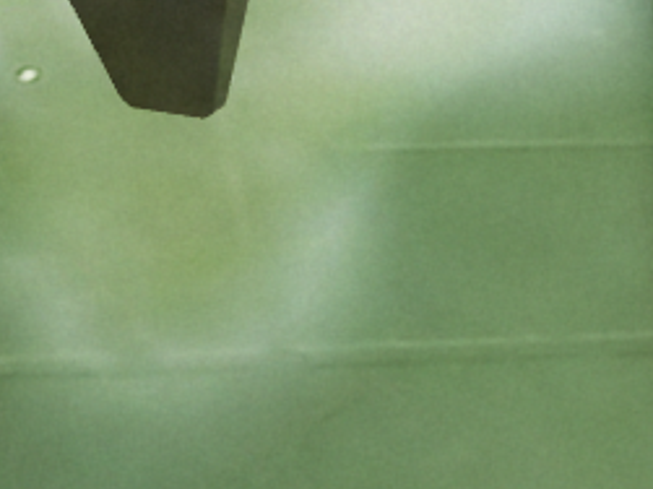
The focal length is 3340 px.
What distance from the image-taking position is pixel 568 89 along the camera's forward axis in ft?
1.544

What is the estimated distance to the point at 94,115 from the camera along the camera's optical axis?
18.00 inches

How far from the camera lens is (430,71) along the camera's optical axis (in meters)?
0.471

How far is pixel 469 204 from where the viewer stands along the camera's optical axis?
1.474 ft

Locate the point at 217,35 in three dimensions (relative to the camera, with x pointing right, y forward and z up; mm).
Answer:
(-12, 381, 24)

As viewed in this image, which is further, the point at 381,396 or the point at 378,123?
the point at 378,123

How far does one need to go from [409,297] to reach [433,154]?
0.100 feet

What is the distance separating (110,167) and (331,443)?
59 millimetres

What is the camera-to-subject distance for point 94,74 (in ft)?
1.524

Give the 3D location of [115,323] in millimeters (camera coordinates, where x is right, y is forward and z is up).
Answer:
(-27, 425, -10)

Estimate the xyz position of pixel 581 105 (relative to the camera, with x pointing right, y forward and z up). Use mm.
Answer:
(36, 468, 20)

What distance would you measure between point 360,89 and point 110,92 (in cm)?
3.5

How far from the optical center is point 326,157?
1.491ft

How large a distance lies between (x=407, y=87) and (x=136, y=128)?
40mm

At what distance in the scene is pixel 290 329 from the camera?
427 millimetres

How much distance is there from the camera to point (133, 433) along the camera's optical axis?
0.410m

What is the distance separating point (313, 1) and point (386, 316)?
6.9cm

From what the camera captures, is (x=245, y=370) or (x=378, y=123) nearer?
(x=245, y=370)

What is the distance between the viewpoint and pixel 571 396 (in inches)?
16.59

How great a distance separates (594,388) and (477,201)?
0.039m
